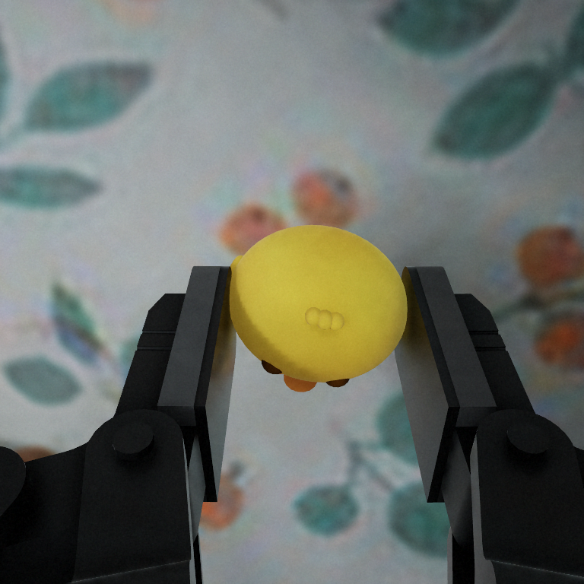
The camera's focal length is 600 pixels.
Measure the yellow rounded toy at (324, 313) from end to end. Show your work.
Actual size ≈ 3.0 cm
Edge pixels: (271, 234), (364, 373)
Apparent size = sqrt((364 - 271)^2 + (373 - 234)^2) = 167 px
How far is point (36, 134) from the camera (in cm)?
18.0
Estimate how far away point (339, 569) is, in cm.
23.2
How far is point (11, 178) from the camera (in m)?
0.185
